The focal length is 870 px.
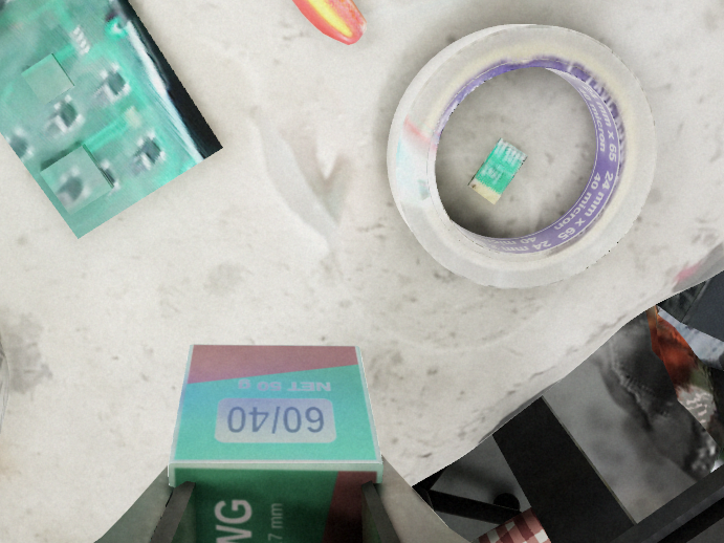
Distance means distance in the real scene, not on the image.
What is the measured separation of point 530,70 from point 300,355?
23.8 cm

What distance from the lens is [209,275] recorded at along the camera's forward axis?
14.36 inches

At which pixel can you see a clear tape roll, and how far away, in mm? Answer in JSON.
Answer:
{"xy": [457, 71], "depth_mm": 326}

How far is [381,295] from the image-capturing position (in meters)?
0.376

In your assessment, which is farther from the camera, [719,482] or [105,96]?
[719,482]

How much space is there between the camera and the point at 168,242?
1.177 ft

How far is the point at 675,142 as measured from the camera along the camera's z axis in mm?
371

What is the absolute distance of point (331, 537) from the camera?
0.128 meters

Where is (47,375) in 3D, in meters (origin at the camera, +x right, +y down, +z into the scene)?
(-0.136, 0.045, 0.369)

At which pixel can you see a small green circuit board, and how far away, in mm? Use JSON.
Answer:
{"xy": [503, 170], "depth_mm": 363}

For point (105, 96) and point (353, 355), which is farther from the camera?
point (105, 96)

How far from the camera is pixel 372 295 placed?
14.79 inches

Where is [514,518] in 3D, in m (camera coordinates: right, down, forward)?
(0.167, 0.270, 0.957)

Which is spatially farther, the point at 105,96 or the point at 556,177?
the point at 556,177

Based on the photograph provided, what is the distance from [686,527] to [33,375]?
30.3 cm

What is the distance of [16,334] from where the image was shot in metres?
0.362

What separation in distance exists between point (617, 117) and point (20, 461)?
291mm

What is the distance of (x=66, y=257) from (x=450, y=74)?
0.563 ft

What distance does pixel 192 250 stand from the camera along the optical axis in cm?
36.1

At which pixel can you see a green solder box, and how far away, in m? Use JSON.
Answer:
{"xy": [259, 520], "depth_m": 0.126}
